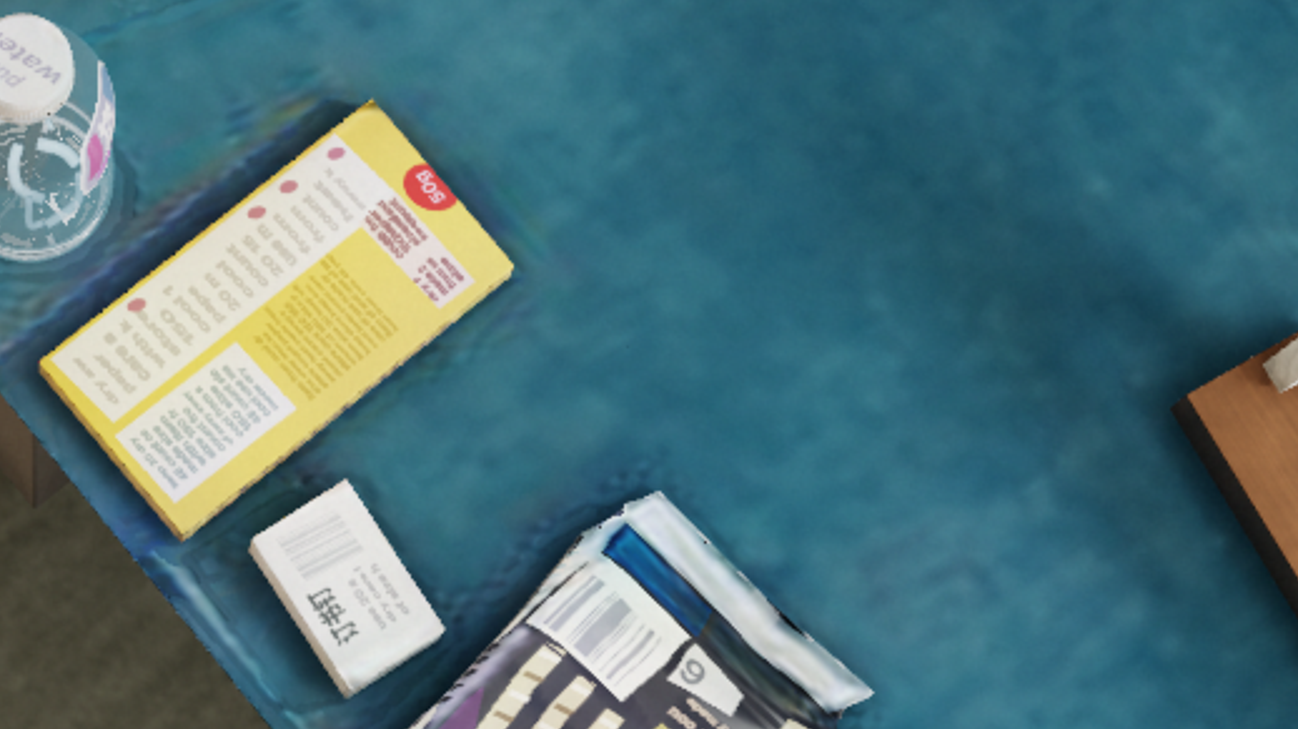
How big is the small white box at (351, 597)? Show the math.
Real span ≈ 6.4 cm
Endpoints: (295, 511), (396, 665)
Span in the image = √((396 - 295)² + (665 - 511)²) = 184 px
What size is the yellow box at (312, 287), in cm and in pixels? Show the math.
Real span ≈ 15.4 cm
Endpoints: (108, 453), (443, 182)
Span in the image = √((443 - 108)² + (453 - 182)²) = 431 px
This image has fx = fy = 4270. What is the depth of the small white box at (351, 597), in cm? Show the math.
Distance = focal length · real span / span in the image = 4270 · 6.4 / 184 = 148.5 cm
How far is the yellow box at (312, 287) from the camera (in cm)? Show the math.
Distance = focal length · real span / span in the image = 4270 · 15.4 / 431 = 152.6 cm
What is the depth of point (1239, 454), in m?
1.513
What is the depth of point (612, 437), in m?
1.522
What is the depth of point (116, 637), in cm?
223.8
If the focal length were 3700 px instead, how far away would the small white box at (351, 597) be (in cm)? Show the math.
Distance = focal length · real span / span in the image = 3700 · 6.4 / 184 = 128.7 cm
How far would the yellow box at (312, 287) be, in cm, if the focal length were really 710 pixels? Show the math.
Distance = focal length · real span / span in the image = 710 · 15.4 / 431 = 25.4 cm
